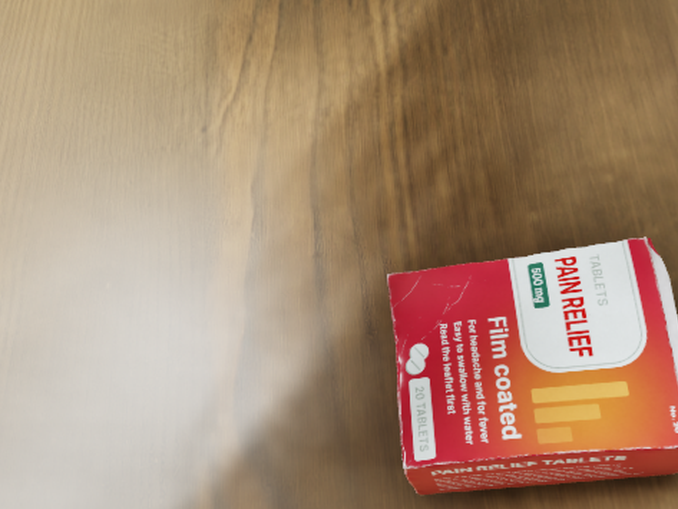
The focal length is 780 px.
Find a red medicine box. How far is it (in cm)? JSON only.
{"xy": [592, 402], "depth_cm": 22.8}
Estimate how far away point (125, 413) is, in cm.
30.5
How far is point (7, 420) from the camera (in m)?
0.317
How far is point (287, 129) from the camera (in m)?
0.345
